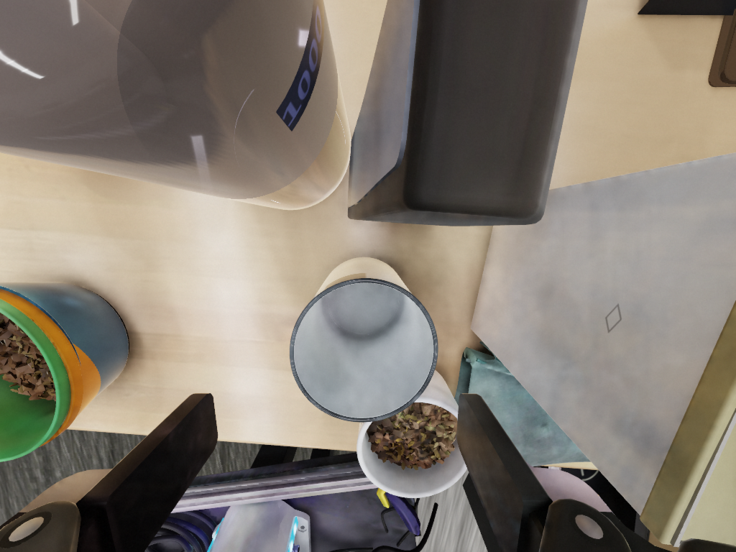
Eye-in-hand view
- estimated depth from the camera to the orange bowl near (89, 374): 7.3 in
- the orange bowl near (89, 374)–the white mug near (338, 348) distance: 6.9 in
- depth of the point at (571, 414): 4.3 in
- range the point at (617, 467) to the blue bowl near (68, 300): 12.6 in
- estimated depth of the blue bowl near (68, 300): 7.5 in
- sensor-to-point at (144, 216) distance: 8.1 in
